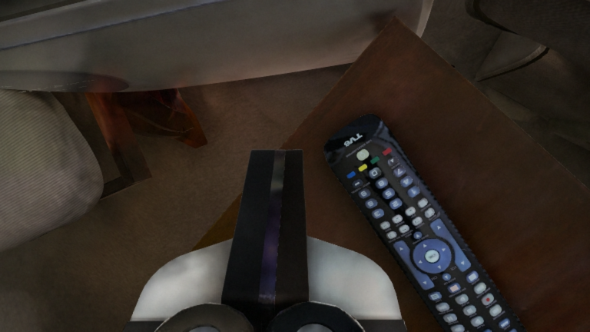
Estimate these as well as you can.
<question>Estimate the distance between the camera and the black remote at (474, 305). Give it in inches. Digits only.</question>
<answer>10.2</answer>
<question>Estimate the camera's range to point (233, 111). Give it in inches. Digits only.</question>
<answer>36.7</answer>
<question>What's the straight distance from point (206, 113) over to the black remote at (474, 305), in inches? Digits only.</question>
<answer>32.0</answer>
